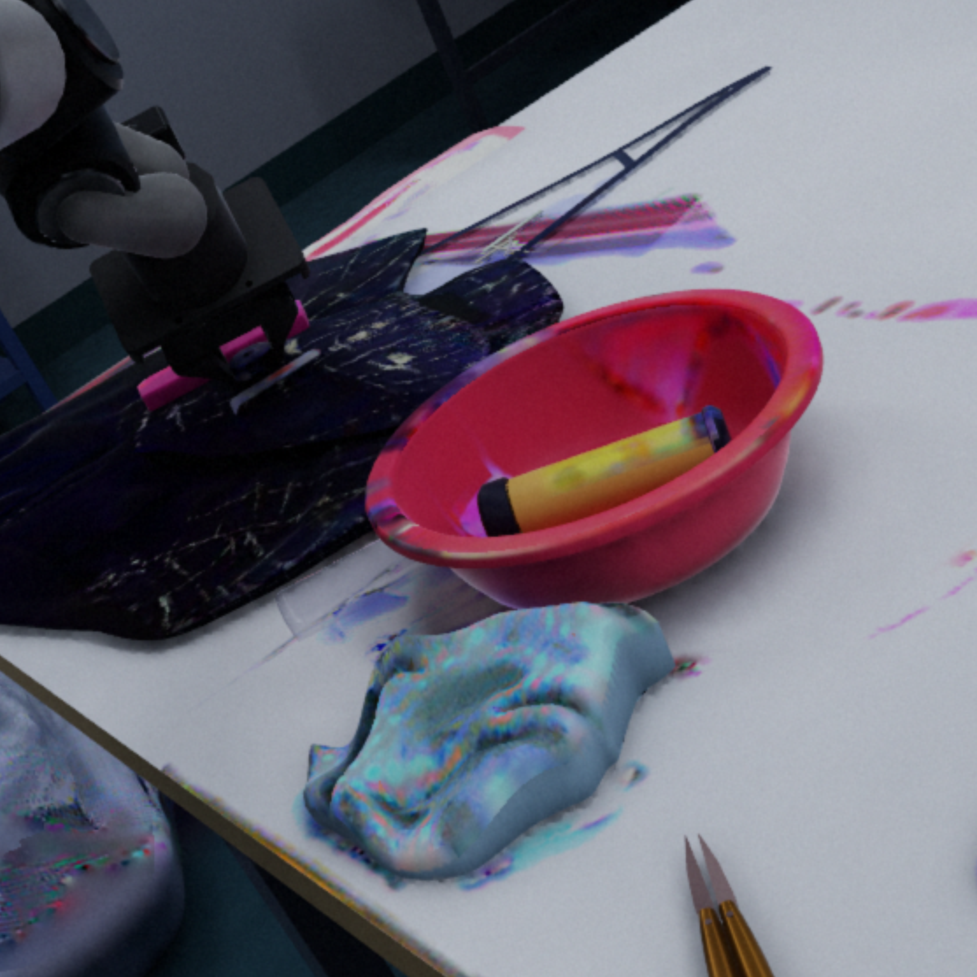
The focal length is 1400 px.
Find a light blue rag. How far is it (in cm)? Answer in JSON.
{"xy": [506, 732], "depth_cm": 44.8}
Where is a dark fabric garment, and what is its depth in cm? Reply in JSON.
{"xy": [285, 488], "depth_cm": 70.2}
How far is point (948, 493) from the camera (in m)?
0.49
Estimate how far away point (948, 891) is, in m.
0.36
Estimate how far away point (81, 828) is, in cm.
168.2
